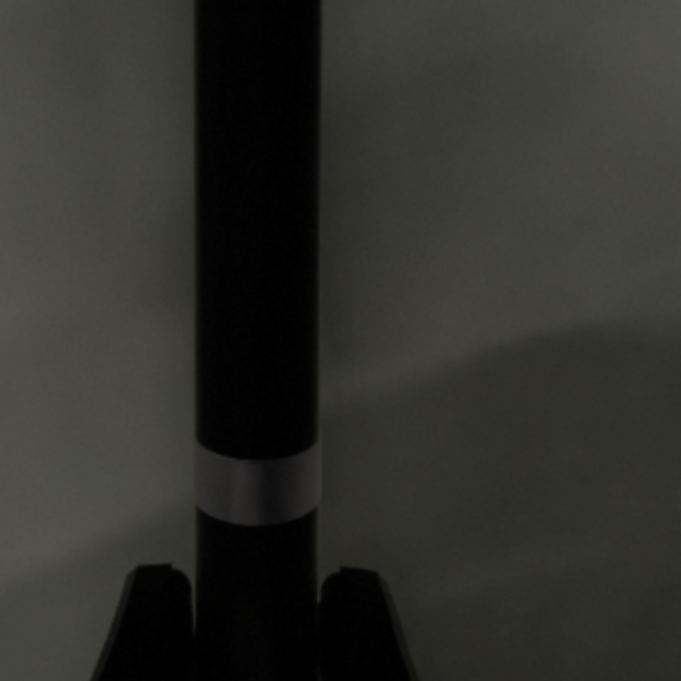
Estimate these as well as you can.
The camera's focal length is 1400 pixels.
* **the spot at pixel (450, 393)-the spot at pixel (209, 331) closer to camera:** spot at pixel (209, 331)
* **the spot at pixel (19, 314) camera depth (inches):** 6.0
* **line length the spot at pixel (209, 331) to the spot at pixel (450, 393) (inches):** 1.9
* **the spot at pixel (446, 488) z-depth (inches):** 5.9
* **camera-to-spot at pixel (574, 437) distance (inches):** 5.8
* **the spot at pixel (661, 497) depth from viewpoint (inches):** 5.8
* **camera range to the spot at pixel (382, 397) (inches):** 5.8
